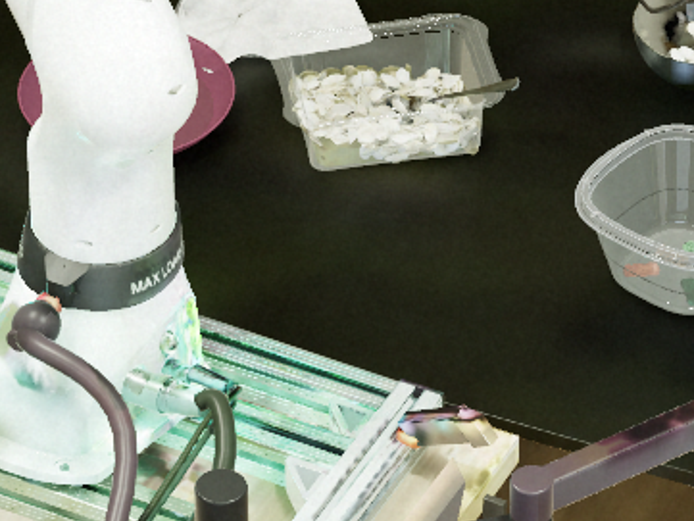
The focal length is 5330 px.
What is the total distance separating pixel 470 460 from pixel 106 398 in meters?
0.323

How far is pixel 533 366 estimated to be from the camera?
433.0 cm

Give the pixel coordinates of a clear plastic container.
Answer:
(673,208)

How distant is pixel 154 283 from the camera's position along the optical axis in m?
4.081

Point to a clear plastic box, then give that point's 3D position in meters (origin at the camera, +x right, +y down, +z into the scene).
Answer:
[350, 50], at (0.003, -0.180, 4.577)

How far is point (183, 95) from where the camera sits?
3.895m

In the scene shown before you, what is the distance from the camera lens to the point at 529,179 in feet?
14.815

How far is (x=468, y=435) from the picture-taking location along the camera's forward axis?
407.6 centimetres

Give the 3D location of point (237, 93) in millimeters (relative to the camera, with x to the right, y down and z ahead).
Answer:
(-95, -145, 4610)

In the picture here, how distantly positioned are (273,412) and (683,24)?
68.7 centimetres

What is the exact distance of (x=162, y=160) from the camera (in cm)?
402.3

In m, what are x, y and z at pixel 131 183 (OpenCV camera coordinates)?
(-0.162, -0.058, 4.012)

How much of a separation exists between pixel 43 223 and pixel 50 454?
178mm

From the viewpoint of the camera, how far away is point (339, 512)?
4062mm

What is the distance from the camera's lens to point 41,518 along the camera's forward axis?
13.471 ft
